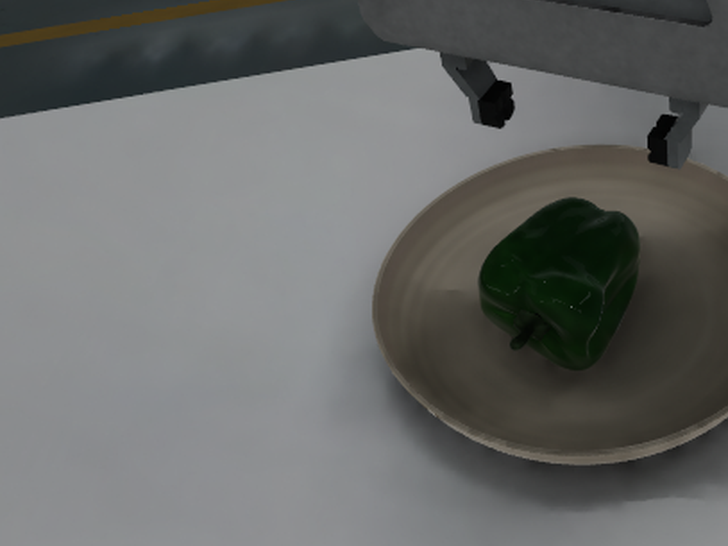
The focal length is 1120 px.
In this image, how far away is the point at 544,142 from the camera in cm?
72.0

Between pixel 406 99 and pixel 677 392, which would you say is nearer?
pixel 677 392

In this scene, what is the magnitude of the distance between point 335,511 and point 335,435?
46 millimetres

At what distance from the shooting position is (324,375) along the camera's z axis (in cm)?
61.5

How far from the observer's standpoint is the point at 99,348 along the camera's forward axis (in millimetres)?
668

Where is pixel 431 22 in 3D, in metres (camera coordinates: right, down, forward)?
(0.031, -0.113, 0.502)

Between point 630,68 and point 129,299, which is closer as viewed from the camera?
point 630,68

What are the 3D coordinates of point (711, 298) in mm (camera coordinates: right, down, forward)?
(186, 14, 588)

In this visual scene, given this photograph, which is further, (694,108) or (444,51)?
(444,51)

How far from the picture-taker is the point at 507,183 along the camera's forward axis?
66.8cm

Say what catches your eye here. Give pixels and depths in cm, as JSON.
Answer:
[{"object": "green pepper", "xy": [564, 312], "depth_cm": 53.2}]

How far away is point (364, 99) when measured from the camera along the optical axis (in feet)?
2.609

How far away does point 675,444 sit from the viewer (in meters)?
0.511

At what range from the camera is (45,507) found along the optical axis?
0.591 meters

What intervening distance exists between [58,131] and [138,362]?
26.3 cm

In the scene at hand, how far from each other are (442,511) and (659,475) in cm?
10.5

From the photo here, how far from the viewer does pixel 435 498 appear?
54.3 cm

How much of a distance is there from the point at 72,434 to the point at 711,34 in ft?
1.301
